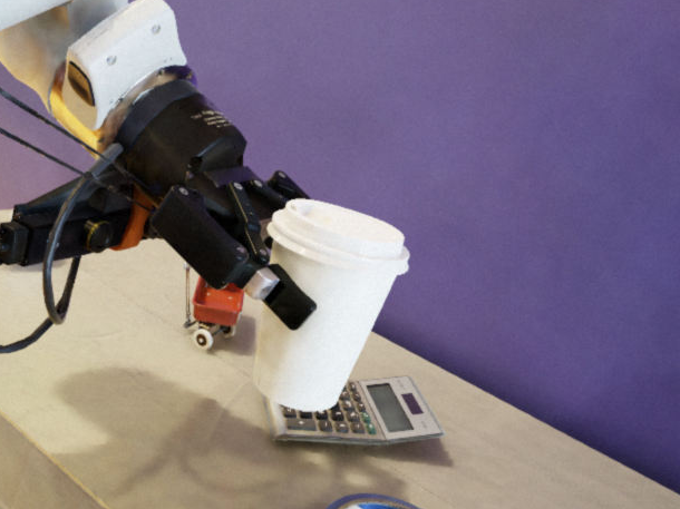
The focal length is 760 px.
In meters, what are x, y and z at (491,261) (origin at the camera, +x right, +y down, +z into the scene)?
(0.160, 0.008, 0.817)

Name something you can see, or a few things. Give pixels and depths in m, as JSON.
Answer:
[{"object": "red toy wagon", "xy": [220, 301], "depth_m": 0.793}]

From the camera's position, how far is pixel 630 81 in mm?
723

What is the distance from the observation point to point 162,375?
0.66 m

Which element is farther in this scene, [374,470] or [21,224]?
[374,470]

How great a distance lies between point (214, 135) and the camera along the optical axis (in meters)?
0.47

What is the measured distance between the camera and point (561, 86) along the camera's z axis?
76.0 cm

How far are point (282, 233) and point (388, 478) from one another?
10.02 inches

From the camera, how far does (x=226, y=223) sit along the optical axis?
469 mm

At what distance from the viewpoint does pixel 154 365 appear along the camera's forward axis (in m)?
0.68

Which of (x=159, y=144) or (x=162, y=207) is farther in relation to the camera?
(x=159, y=144)

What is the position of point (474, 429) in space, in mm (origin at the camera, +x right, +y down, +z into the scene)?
(127, 166, 715)

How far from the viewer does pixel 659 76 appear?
708 millimetres

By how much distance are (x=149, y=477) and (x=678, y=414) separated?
0.49 m

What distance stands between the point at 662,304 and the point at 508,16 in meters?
0.32

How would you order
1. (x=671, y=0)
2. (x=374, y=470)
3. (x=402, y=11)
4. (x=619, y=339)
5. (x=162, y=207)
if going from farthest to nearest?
(x=402, y=11) → (x=619, y=339) → (x=671, y=0) → (x=374, y=470) → (x=162, y=207)

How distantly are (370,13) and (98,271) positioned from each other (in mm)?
420

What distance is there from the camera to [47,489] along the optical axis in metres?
0.53
